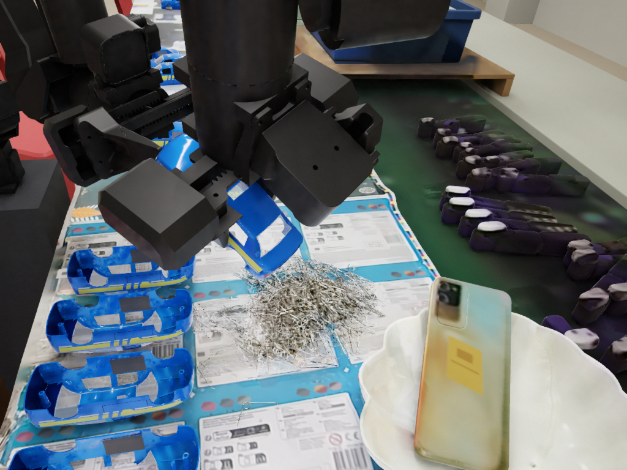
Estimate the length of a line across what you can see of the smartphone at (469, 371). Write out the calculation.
Physical span: about 16.0 cm
Opposite edges: (459, 468), (479, 285)
Apparent span = sqrt((479 - 459)^2 + (468 - 285)^2) = 184 px
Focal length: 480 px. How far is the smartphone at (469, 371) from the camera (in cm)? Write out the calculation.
Depth = focal length * physical span / apparent span = 480 * 16.0 / 184 = 41.7 cm
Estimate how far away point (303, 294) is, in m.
0.524
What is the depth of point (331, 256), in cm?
60.7
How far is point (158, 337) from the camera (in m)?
0.456
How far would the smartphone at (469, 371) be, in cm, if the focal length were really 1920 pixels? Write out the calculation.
Depth = focal length * physical span / apparent span = 1920 * 16.0 / 184 = 167.0 cm
